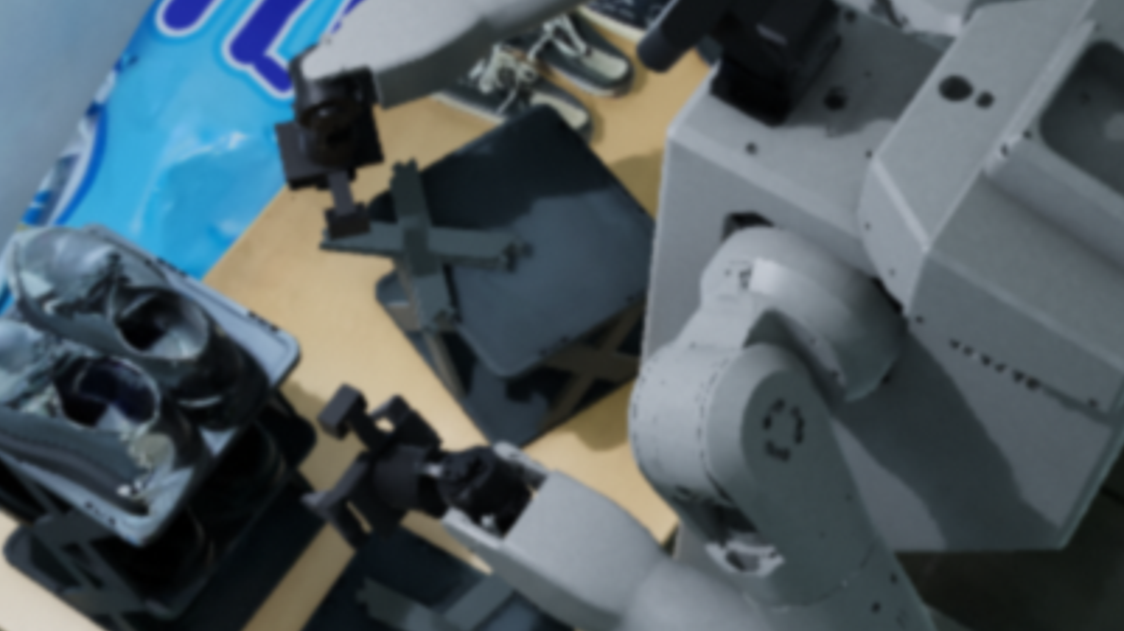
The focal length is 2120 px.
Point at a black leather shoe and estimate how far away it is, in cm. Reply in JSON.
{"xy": [77, 438], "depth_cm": 187.8}
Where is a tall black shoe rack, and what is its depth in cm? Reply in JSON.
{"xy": [276, 545], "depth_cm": 224.4}
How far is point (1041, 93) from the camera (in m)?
1.403
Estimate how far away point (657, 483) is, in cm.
156.4
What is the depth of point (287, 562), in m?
2.229
